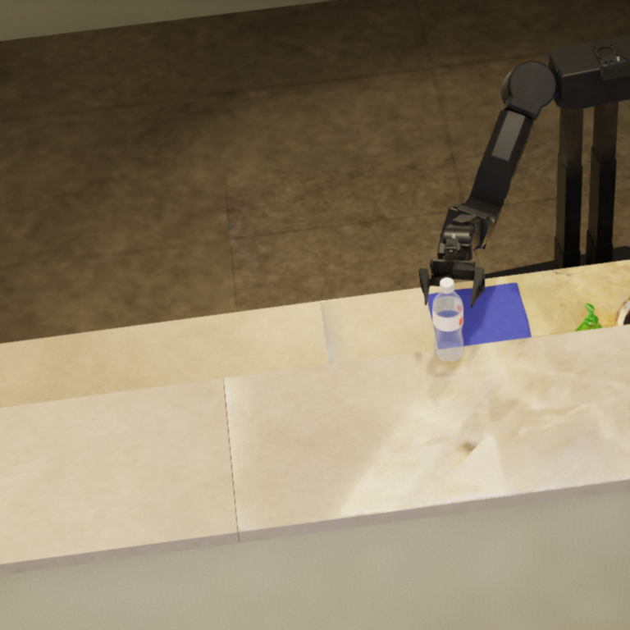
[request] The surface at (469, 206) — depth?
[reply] 4.34 m from the camera.
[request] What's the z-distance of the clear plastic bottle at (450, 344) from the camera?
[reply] 4.01 m from the camera.
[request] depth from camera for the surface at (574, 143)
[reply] Looks like 4.65 m.
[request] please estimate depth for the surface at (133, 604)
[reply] It's roughly 4.01 m from the lens.
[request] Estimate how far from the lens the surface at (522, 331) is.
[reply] Its depth is about 4.40 m.
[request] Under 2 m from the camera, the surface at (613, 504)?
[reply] No.
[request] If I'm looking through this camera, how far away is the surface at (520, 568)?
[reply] That's 4.05 m.
